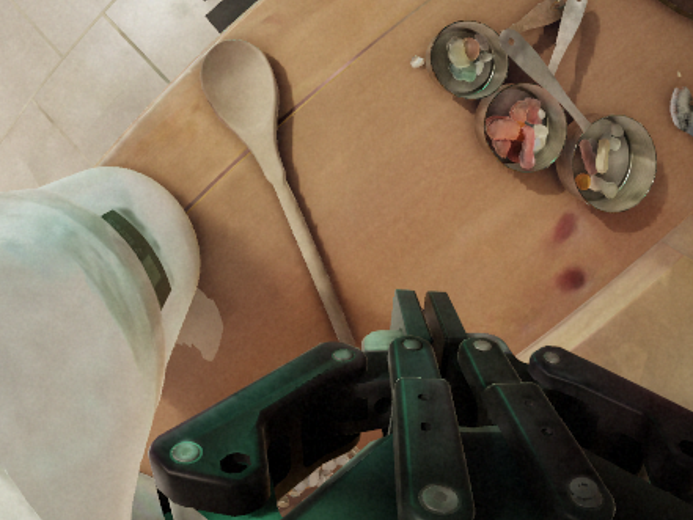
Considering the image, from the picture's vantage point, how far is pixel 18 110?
1165 mm

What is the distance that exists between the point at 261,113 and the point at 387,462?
331 millimetres

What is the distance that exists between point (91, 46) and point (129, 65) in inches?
5.00

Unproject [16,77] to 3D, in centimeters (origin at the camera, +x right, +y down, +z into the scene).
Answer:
(-91.1, -53.0, 113.5)

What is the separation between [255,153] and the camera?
1.249ft

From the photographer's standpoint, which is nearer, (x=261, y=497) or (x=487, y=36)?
(x=261, y=497)

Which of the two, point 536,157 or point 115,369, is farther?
point 536,157

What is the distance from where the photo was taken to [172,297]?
0.300m

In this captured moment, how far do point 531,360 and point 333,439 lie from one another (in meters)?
0.055

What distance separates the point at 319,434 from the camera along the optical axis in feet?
0.406

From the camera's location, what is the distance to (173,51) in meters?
1.150

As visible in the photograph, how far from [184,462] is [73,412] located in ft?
0.277

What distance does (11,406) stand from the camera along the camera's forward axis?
10.9 centimetres

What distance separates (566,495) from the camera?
2.75 inches

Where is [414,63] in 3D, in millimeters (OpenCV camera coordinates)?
(53, -154, 372)

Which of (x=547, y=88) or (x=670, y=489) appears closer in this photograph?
(x=670, y=489)

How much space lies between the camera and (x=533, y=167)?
38.4 centimetres
